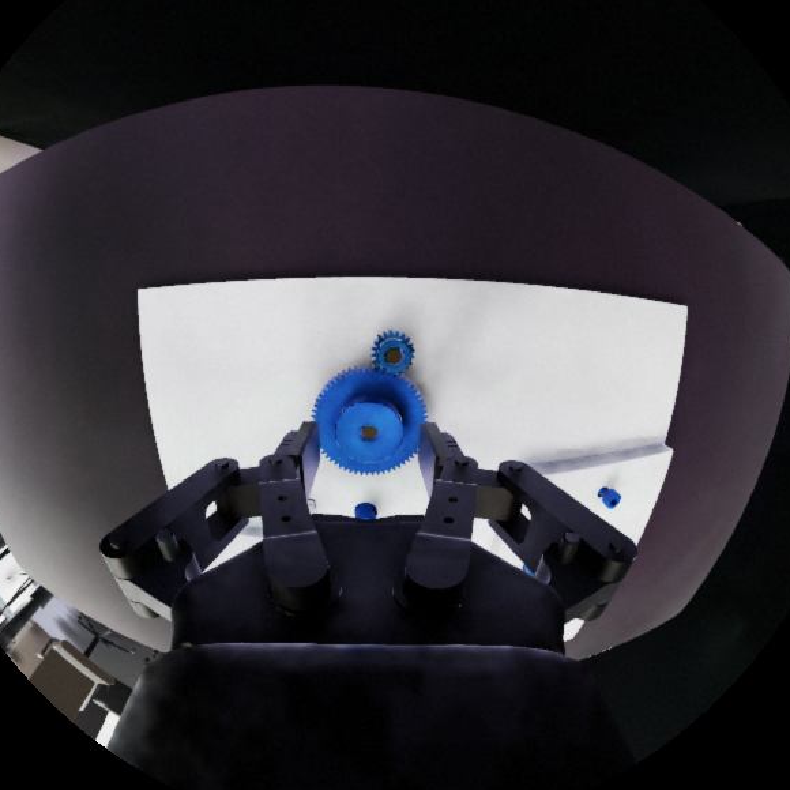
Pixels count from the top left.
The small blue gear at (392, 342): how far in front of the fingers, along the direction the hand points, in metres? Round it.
~0.01 metres.

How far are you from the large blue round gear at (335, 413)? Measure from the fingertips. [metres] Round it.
~0.03 metres.

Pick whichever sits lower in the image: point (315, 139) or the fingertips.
The fingertips.

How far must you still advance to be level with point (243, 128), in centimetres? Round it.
~4 centimetres.

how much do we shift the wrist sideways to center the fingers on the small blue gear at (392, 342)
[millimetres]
11 millimetres to the right.

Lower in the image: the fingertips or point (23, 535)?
Point (23, 535).

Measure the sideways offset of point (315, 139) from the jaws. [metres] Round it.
0.03 metres to the left.

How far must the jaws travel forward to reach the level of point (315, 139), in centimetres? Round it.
~4 centimetres.

